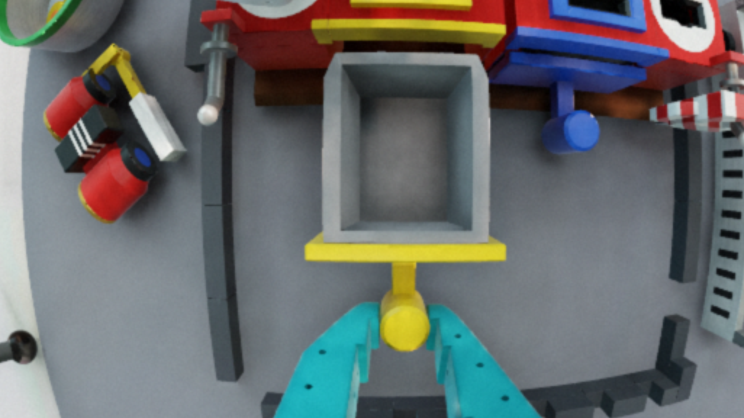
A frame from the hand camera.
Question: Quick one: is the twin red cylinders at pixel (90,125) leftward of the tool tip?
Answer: yes

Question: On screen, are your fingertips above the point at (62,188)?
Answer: no

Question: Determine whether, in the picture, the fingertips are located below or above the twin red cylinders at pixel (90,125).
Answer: below

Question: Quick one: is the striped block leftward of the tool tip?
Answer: no

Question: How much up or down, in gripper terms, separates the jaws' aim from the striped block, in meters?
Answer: up by 0.054 metres

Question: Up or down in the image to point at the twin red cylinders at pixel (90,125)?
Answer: up

